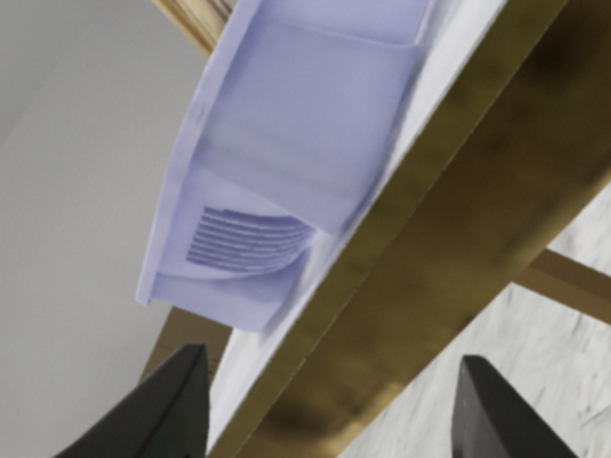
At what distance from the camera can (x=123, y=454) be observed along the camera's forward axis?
0.082 meters

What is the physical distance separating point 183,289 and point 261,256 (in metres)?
0.090

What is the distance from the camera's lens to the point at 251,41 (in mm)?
383

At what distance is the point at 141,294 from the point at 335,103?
219 mm

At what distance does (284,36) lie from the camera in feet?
1.278

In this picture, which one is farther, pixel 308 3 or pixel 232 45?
pixel 308 3

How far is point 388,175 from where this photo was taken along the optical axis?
362mm

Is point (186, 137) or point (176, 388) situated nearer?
point (176, 388)

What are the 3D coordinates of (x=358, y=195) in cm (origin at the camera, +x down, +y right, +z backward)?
(-1.5, 2.3, -38.4)

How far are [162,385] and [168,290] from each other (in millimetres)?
461

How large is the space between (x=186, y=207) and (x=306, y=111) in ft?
0.306

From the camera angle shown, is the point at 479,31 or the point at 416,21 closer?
the point at 479,31

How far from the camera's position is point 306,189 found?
38.8 centimetres

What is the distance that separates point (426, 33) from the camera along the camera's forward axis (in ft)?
1.413

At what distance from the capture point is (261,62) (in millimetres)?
381

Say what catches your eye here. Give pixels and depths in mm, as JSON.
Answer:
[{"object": "purple dish rack", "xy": [237, 201], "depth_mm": 421}]

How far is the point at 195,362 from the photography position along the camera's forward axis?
4.26 inches

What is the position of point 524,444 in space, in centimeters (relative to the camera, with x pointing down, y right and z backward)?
(2.2, 2.2, -8.7)
